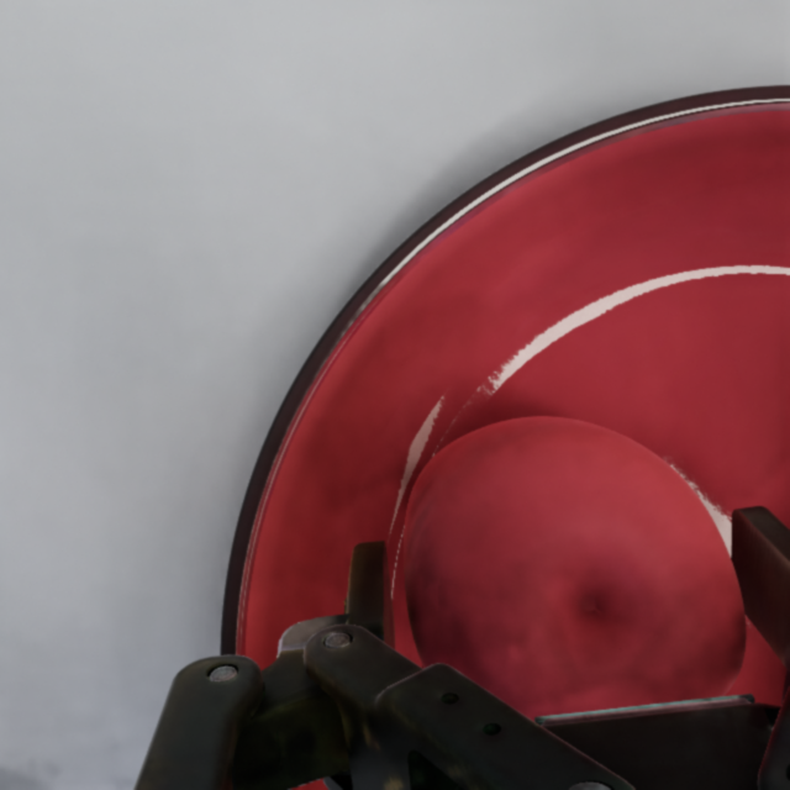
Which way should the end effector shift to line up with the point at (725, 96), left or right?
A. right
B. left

A.

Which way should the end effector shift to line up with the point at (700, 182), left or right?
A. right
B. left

A.

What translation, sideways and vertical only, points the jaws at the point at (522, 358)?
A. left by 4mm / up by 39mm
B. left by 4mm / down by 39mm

A.

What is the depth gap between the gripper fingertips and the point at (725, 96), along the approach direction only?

13mm

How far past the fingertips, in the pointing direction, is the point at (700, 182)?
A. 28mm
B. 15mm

A.

